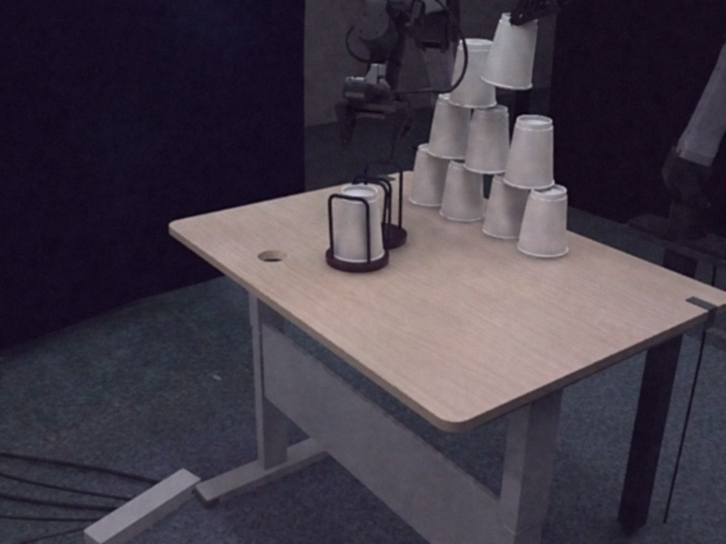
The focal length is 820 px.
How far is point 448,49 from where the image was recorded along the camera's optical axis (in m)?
1.62

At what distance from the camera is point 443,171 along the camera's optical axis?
161.3 cm

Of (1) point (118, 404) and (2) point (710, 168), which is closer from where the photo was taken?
(2) point (710, 168)

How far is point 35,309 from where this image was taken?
7.835 ft

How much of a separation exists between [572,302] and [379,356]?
34.2cm

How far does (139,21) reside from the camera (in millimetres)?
2338

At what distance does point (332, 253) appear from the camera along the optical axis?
4.429 feet

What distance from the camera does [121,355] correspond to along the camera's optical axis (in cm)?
234.1

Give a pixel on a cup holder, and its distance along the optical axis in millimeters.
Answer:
(390, 234), 1418 millimeters

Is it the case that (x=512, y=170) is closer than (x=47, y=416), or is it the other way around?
(x=512, y=170)

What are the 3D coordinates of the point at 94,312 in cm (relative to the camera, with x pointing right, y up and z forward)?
(-83.6, -12.5, 254.3)

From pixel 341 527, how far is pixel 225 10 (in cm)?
159.4

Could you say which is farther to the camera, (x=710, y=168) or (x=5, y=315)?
(x=5, y=315)

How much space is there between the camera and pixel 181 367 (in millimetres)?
2284

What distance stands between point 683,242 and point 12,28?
170.7 cm

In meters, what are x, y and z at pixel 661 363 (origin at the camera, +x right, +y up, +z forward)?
(0.556, -0.170, 1.526)

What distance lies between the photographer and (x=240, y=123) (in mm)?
2677

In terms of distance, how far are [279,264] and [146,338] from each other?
3.950ft
